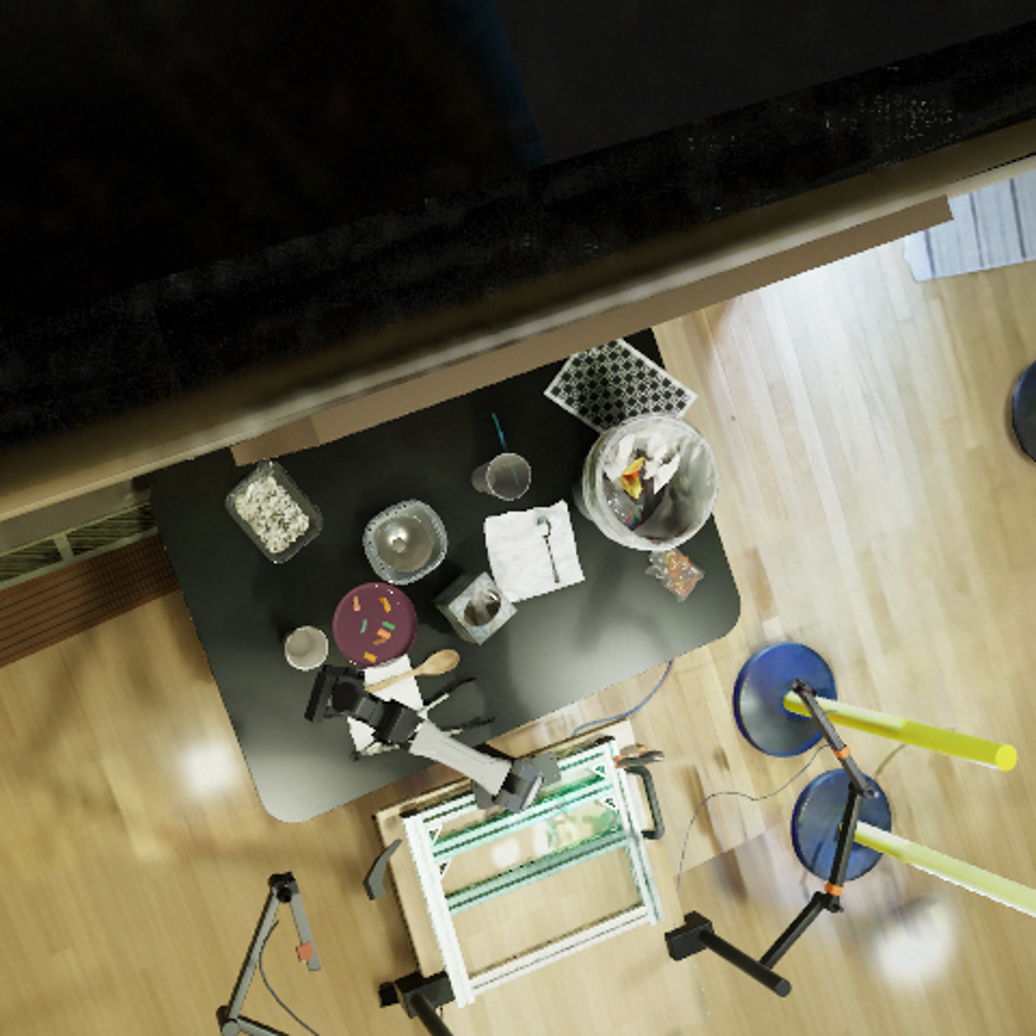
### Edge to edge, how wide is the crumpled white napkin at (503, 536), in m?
0.20 m

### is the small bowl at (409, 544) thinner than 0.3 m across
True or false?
true

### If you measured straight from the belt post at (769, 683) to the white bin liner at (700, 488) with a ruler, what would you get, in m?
1.30 m

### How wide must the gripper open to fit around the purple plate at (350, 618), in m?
0.18 m

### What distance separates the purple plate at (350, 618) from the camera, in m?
2.80 m

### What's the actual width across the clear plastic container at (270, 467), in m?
0.19 m

